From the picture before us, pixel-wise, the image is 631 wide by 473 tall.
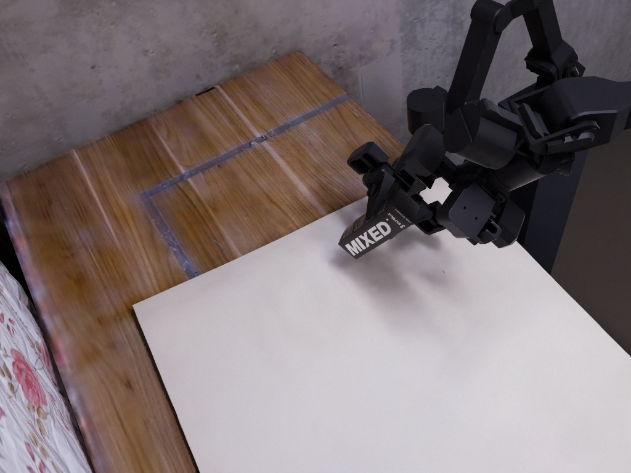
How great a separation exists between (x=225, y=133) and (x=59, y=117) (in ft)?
1.112

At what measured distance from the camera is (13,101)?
1.222 m

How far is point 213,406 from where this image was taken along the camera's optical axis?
0.924 m

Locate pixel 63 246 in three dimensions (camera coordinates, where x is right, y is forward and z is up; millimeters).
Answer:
(-472, 1175, -18)

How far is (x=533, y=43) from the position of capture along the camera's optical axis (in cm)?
110.9

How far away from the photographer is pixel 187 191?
4.030ft

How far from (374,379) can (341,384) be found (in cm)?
4.9

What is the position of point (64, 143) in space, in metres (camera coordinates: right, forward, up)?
(-0.533, 1.333, 0.197)

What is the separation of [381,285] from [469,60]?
381mm

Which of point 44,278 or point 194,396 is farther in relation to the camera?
point 44,278

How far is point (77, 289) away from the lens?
1.107 m

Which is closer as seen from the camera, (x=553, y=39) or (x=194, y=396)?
(x=194, y=396)

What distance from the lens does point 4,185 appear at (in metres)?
1.299

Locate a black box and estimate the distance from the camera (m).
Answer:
(362, 231), 0.956 m

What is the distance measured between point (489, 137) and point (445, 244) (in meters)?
0.411

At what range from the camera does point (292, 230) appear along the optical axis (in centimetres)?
113.5

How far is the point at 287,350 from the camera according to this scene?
96.9 cm

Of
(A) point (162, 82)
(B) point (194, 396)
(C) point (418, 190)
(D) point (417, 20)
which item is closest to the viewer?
(C) point (418, 190)
